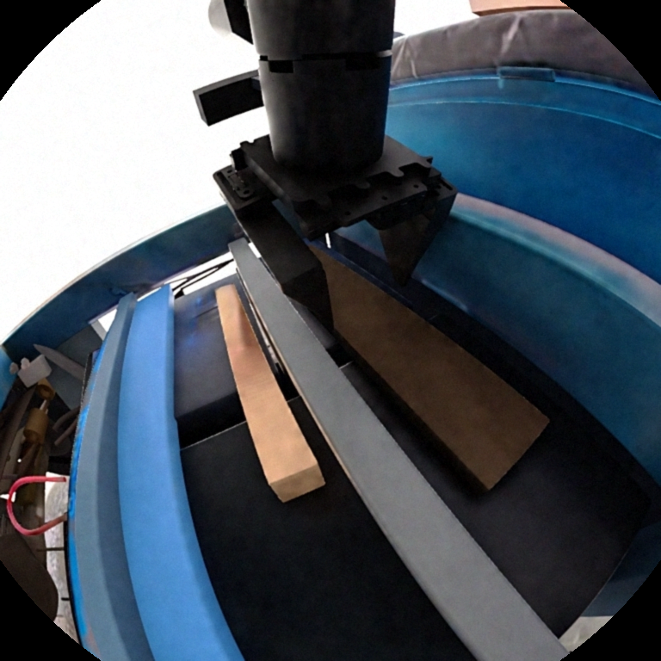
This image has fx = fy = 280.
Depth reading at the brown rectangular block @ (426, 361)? Roughly 16.1 centimeters from the viewpoint.
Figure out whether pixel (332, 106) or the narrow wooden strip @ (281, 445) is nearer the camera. Pixel (332, 106) is nearer the lens.
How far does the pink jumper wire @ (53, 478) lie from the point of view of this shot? 12.8 centimeters from the camera.
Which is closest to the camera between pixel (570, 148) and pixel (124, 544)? The nearer one is pixel (124, 544).
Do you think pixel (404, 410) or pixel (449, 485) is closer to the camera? Going with pixel (449, 485).
